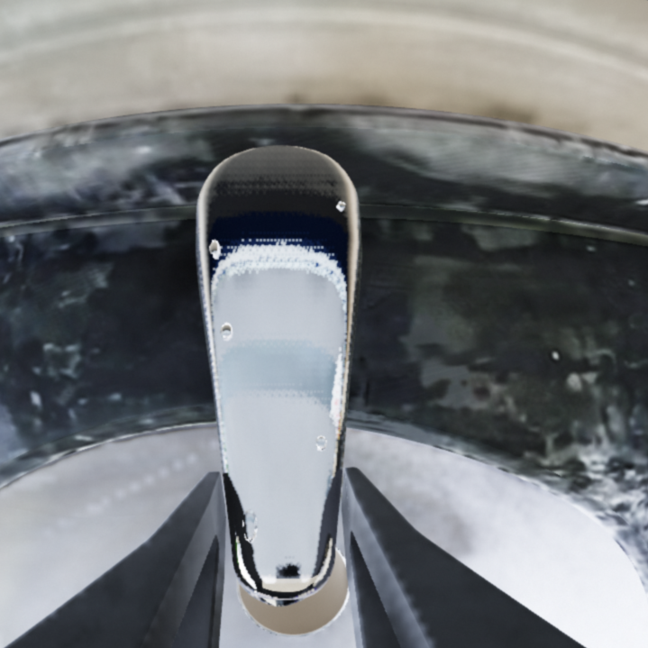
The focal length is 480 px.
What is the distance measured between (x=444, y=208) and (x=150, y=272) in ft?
0.563

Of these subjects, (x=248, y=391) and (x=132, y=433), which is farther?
(x=132, y=433)

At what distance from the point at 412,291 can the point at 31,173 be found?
0.215 meters

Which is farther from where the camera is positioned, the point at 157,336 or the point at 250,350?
the point at 157,336

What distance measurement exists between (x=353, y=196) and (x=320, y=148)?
9.7 cm

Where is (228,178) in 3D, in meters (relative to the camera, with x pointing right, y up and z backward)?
(-0.027, 0.042, -0.132)

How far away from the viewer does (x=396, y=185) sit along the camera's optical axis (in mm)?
248

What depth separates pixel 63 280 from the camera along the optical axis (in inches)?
9.78

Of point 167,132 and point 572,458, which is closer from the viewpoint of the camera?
point 167,132

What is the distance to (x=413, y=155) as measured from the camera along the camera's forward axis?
223 mm

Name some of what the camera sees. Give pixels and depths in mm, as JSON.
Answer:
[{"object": "silver tap lever", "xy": [295, 361], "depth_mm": 112}]

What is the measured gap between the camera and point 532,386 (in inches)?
9.53

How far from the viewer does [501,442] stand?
0.758ft

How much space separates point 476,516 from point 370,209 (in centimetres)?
23.3

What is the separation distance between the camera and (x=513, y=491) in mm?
274

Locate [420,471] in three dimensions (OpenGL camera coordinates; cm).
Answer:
(6.6, -9.7, -30.2)

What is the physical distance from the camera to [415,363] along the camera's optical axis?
0.242m

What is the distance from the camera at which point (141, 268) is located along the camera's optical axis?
0.829 feet
